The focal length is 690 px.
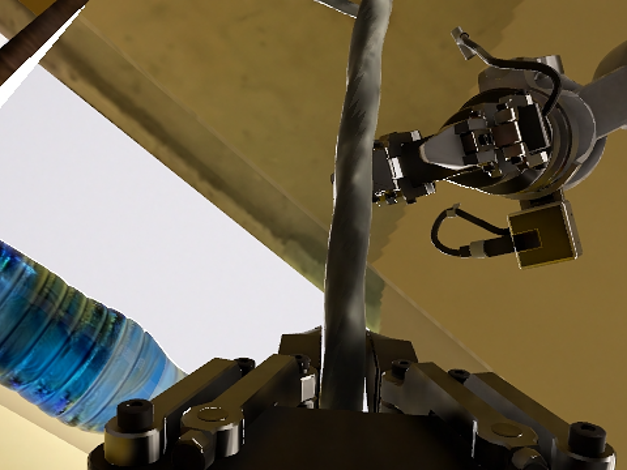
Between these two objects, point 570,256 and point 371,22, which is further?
point 570,256

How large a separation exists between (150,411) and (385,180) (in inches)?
9.52

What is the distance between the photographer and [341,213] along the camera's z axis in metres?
0.23

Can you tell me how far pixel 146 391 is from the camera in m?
0.44

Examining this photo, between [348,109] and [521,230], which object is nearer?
[348,109]

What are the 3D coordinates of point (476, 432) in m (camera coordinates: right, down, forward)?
(0.029, 0.035, 0.122)

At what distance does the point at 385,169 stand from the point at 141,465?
25.1 cm

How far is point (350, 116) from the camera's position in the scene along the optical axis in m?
0.25

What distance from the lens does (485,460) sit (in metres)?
0.12

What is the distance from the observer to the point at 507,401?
0.14m

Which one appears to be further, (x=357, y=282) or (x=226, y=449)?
(x=357, y=282)

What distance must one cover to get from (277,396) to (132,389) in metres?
0.31

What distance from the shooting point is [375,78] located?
0.26m

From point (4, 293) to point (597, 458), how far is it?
36.5cm

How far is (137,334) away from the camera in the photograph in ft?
1.48

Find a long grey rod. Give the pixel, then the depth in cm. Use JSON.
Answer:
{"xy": [342, 380], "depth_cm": 20.9}

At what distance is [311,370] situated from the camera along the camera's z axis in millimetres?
167

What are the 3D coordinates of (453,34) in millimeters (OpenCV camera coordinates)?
(100, -143, 493)
